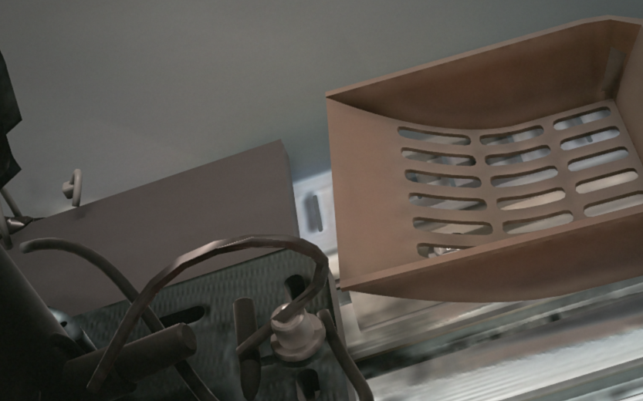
When pixel 334,373 and the brown plastic litter scoop located at 632,70 are compared by distance to the camera, the closer is pixel 334,373.
Looking through the camera, pixel 197,236 is about 13.0 inches away.
The estimated distance from the brown plastic litter scoop located at 632,70 to pixel 636,152 is 1.0 inches.
Relative to the camera, pixel 198,234 sits at a depth of 13.1 inches.
From the viewpoint of this photo, pixel 636,152 is 12.0 inches away.
Along the camera's viewing axis, pixel 336,376 is 10.2 inches out.
Judging by eye, pixel 519,144 is 12.8 inches from the camera.
